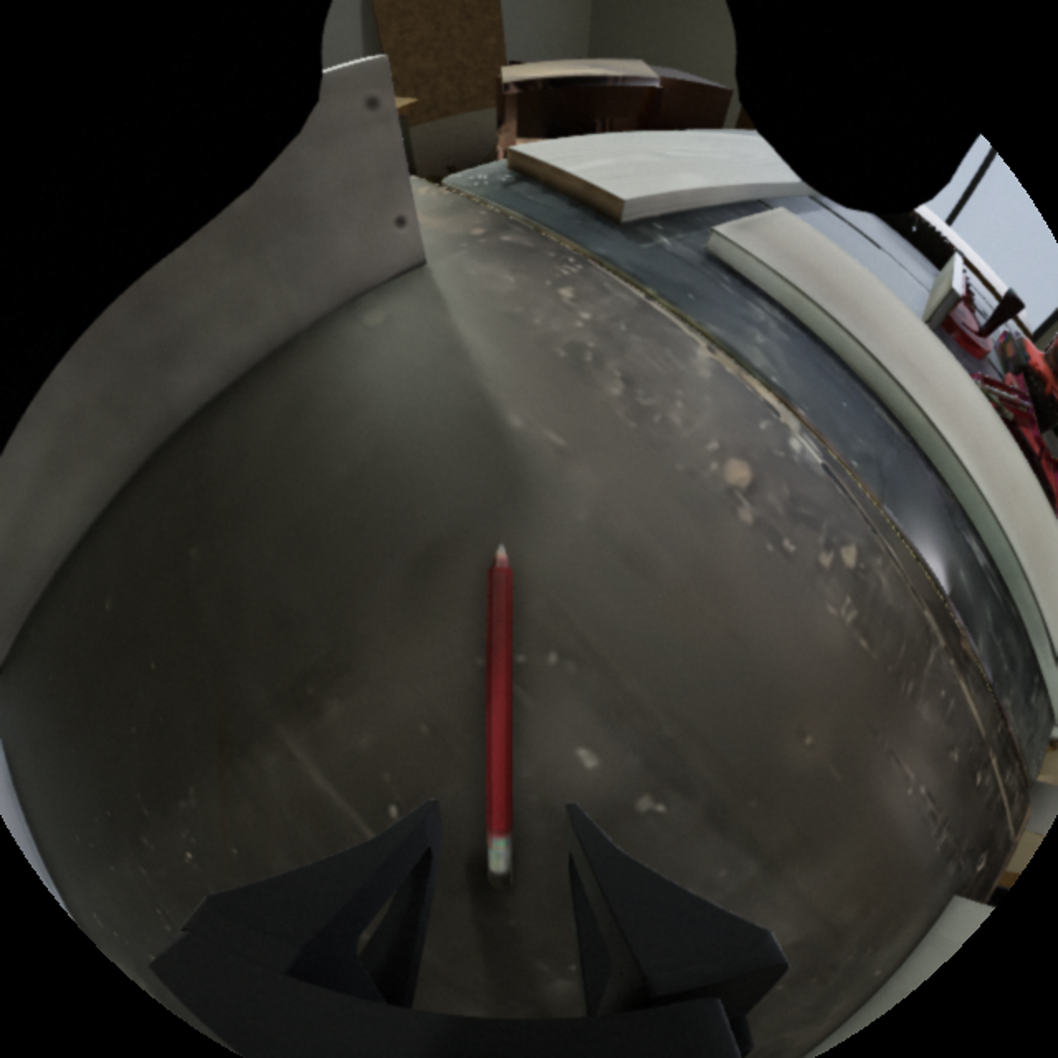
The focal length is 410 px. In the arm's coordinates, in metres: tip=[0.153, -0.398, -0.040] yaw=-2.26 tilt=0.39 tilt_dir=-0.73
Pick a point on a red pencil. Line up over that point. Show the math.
Red pencil: at (493, 681)
Going straight down, the gripper lands at: (504, 806)
Error right in the image ≈ -0.003 m
Error up in the image ≈ 0.042 m
Image right, in the arm's axes = (cos(yaw), sin(yaw)) = (cos(-2.26), sin(-2.26)) = (-0.636, -0.772)
Image up, in the arm's axes = (-sin(yaw), cos(yaw)) = (0.772, -0.636)
Move = error right × image right + error up × image up = -0.003 × (-0.636, -0.772) + 0.042 × (0.772, -0.636) = (0.034, -0.024) m
Target = tip + move = (0.153, -0.398) + (0.034, -0.024) = (0.187, -0.422) m
Distance to move = √(0.034² + (-0.024)²) = 0.042 m
Lined up before the move (within 0.02 m)? 0.042 ≥ 0.02, so no
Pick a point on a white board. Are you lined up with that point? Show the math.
White board: at (690, 177)
Going straight down, the gripper lands at: (504, 806)
Error right in the image ≈ 0.132 m
Error up in the image ≈ 0.373 m
Image right, in the arm's axes = (cos(yaw), sin(yaw)) = (cos(-2.26), sin(-2.26)) = (-0.636, -0.772)
Image up, in the arm's axes = (-sin(yaw), cos(yaw)) = (0.772, -0.636)
Move = error right × image right + error up × image up = 0.132 × (-0.636, -0.772) + 0.373 × (0.772, -0.636) = (0.204, -0.339) m
Target = tip + move = (0.153, -0.398) + (0.204, -0.339) = (0.357, -0.737) m
Distance to move = √(0.204² + (-0.339)²) = 0.396 m
Lined up (within 0.02 m)? 0.396 ≥ 0.02, so no
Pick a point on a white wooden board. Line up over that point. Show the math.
White wooden board: at (956, 438)
Going straight down, the gripper lands at: (504, 806)
Error right in the image ≈ 0.263 m
Error up in the image ≈ 0.146 m
Image right, in the arm's axes = (cos(yaw), sin(yaw)) = (cos(-2.26), sin(-2.26)) = (-0.636, -0.772)
Image up, in the arm's axes = (-sin(yaw), cos(yaw)) = (0.772, -0.636)
Move = error right × image right + error up × image up = 0.263 × (-0.636, -0.772) + 0.146 × (0.772, -0.636) = (-0.055, -0.296) m
Target = tip + move = (0.153, -0.398) + (-0.055, -0.296) = (0.098, -0.694) m
Distance to move = √((-0.055)² + (-0.296)²) = 0.301 m
Lined up before the move (within 0.02 m)? 0.301 ≥ 0.02, so no
